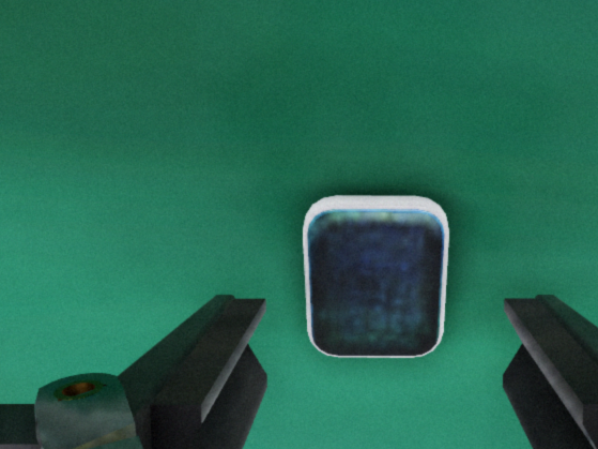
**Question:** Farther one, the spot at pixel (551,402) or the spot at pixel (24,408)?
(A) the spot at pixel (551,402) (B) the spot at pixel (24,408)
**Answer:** A

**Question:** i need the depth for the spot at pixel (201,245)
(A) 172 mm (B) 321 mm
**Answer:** A

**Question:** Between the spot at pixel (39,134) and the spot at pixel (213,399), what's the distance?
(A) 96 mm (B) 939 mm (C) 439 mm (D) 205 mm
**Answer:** A

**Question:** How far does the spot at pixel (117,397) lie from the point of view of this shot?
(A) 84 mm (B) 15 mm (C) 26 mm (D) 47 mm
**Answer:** A

